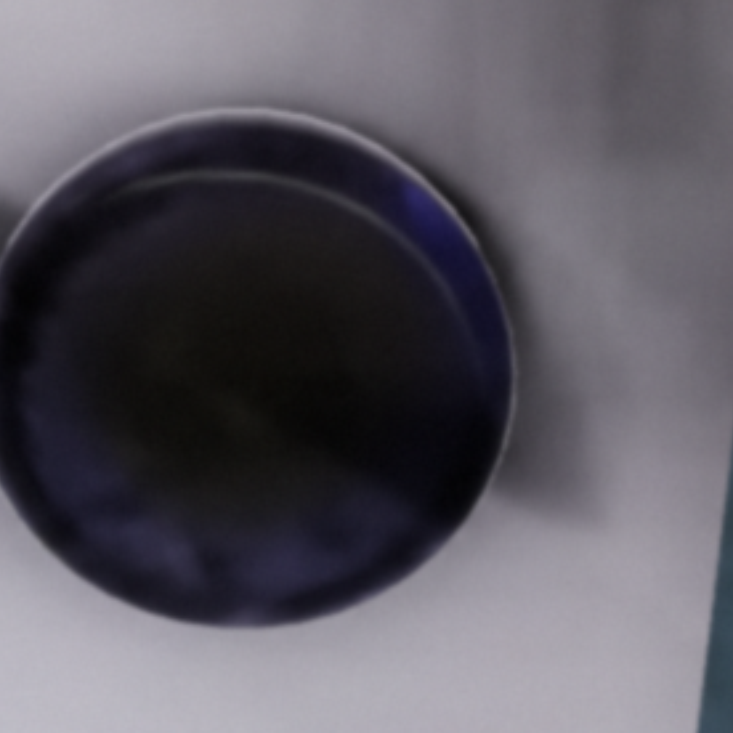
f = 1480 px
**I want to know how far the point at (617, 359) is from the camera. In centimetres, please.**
9.6 cm

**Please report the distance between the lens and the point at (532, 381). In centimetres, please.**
9.6 cm

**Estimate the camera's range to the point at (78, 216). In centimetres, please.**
8.1 cm

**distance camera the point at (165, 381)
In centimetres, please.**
8.4 cm

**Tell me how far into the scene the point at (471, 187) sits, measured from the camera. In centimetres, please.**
9.1 cm

